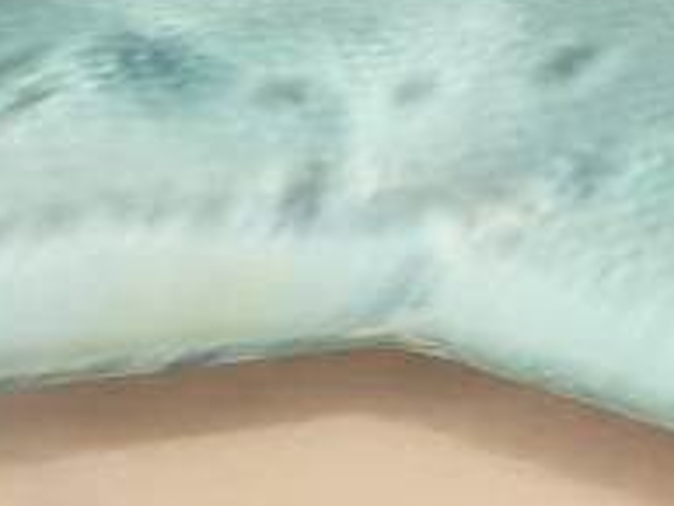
Quick one: depth of the spot at (68, 113)? I'd say 7.6 cm.
What is the depth value of the spot at (490, 137)? Looks like 7.6 cm.
I'd like the distance from the camera to the spot at (130, 176). 7.1 cm.
Estimate depth: the spot at (647, 106). I'd estimate 7.7 cm.
For this image, is the spot at (64, 106) less than 16 cm away from the camera? Reply YES or NO. YES
Looking at this photo, what's the depth of the spot at (630, 280)? Maybe 6.8 cm.
